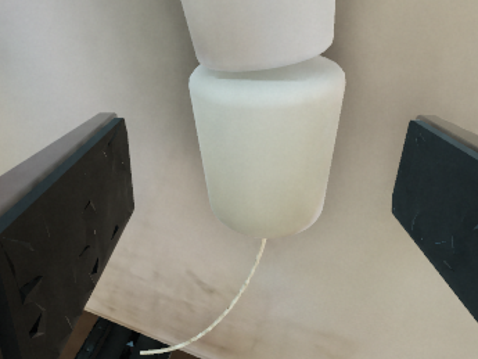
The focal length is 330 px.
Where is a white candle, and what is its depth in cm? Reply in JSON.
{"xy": [263, 169], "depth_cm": 7.6}
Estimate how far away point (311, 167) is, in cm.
7.9
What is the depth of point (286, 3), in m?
0.063
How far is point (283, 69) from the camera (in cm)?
7.6
